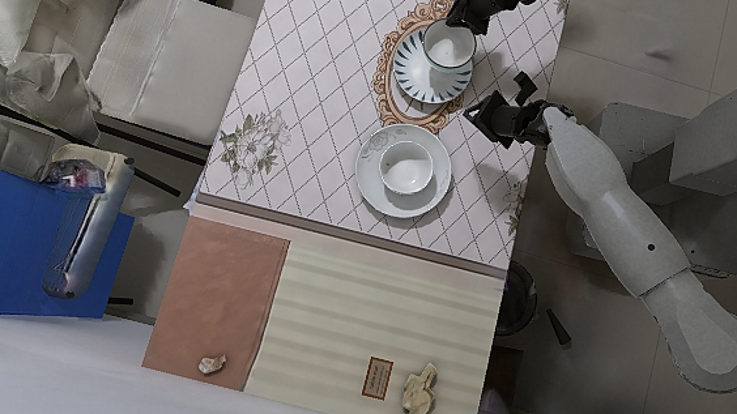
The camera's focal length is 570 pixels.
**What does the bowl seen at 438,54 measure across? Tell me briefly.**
Roughly 0.12 m.

